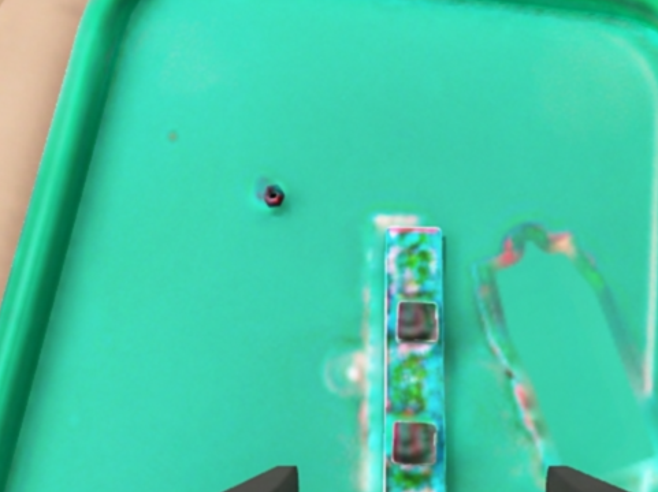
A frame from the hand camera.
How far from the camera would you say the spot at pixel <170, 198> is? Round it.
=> about 19 cm
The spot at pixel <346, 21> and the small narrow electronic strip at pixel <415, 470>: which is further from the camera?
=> the spot at pixel <346, 21>
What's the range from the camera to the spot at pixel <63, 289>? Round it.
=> about 19 cm
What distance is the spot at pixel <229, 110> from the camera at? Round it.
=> about 19 cm
